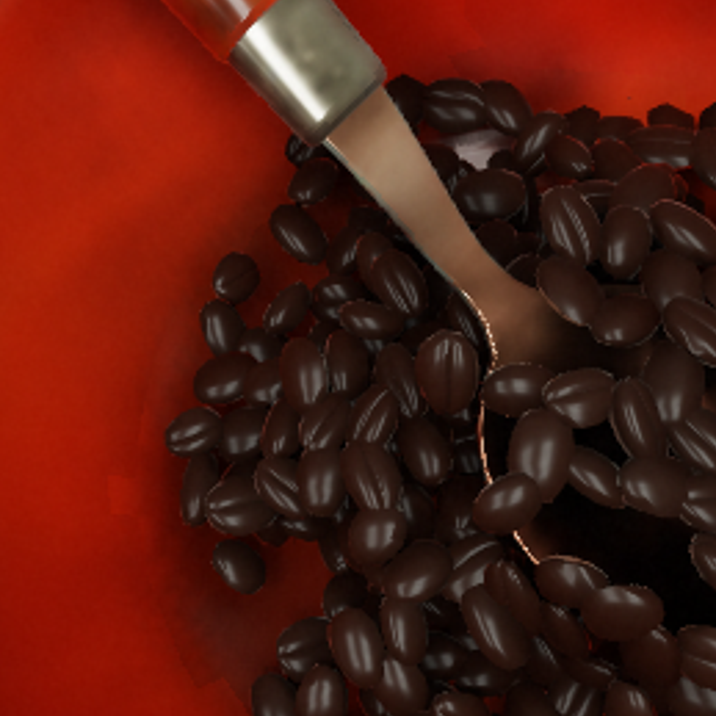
The z-distance from the camera to the surface at (150, 463) is 0.126 metres.
Seen from the camera, the surface at (45, 170) lies at a depth of 0.116 metres.
From the lens, the surface at (518, 584) is about 0.105 metres away.
The camera's distance to the surface at (377, 449) comes out to 0.115 metres.
The real-world distance between the surface at (150, 463) and the surface at (153, 183) is approximately 0.040 metres.
